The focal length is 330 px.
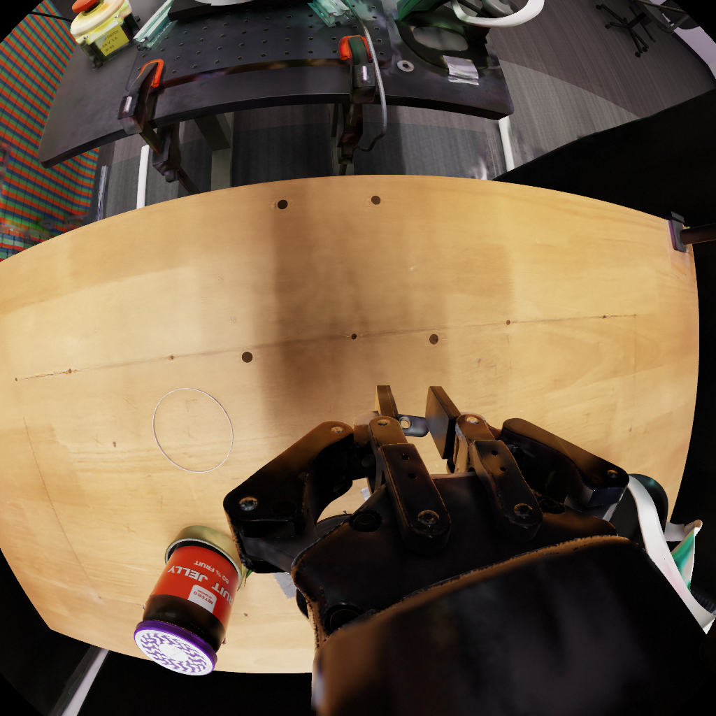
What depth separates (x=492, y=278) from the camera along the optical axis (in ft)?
0.922

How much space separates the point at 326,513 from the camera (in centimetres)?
28.3

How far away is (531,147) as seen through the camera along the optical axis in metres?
1.149

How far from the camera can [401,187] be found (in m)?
0.263

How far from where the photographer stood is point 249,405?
0.265 m

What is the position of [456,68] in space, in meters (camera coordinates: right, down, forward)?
(0.113, -0.333, 0.262)

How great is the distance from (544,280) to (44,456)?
579 millimetres

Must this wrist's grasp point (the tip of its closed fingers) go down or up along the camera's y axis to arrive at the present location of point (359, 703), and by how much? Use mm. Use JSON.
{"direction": "down", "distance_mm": 22}

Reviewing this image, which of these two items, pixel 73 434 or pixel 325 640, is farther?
pixel 73 434

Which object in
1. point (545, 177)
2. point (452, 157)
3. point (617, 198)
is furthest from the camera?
point (452, 157)

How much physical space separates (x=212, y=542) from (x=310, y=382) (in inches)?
7.02

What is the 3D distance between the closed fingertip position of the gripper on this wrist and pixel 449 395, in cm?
12.8

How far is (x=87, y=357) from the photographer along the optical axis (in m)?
0.241

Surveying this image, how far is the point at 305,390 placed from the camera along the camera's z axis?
0.270m

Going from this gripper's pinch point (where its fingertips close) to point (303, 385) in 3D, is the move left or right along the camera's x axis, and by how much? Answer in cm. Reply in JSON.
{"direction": "left", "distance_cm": 7.1}

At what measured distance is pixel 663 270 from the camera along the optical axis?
31.5 cm

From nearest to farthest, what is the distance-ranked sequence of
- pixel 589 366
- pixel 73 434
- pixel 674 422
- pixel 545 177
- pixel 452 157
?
pixel 73 434
pixel 589 366
pixel 674 422
pixel 545 177
pixel 452 157

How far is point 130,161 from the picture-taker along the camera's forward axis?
0.950m

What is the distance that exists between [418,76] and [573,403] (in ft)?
1.322

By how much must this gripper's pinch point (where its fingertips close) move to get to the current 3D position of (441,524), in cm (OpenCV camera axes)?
(-0.6, 1.5, -10.3)

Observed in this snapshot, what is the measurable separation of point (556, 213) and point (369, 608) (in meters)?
0.374

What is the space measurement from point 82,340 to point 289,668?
1.576 ft

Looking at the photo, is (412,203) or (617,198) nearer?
(412,203)

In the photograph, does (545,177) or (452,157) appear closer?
(545,177)

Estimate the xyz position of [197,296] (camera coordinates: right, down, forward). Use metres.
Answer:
(-0.135, -0.052, 0.251)

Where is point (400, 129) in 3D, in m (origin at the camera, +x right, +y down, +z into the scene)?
(0.168, -0.905, 1.077)

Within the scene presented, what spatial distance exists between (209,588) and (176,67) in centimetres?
51.2
